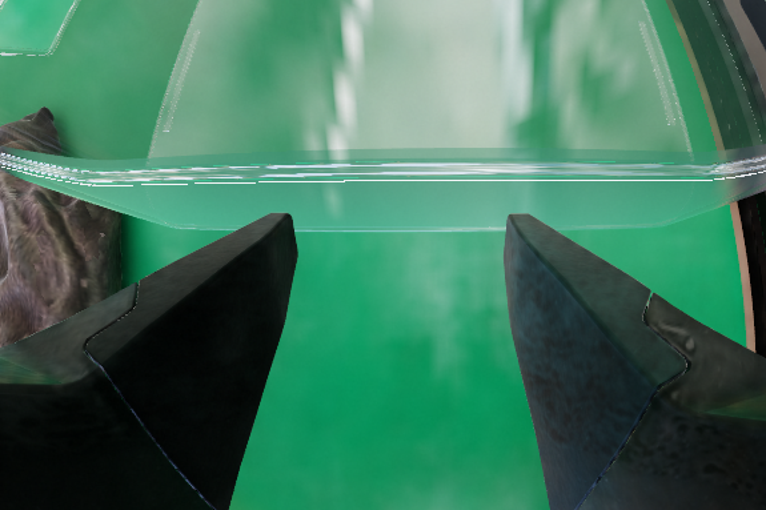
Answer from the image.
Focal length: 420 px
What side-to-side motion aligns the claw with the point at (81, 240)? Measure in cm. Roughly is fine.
left 13
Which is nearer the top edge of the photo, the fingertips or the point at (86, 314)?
the fingertips
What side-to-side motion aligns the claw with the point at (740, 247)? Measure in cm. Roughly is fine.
right 14
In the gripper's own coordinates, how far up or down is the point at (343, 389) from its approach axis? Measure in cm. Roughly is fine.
down 7
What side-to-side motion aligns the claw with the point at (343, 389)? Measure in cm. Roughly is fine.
left 2
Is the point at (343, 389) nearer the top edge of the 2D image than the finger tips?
no
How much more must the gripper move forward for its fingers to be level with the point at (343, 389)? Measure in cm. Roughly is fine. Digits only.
2
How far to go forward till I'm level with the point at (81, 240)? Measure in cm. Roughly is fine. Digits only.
3
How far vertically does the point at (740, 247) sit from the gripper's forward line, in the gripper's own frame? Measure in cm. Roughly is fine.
down 4
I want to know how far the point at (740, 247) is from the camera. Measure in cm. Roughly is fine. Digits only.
14
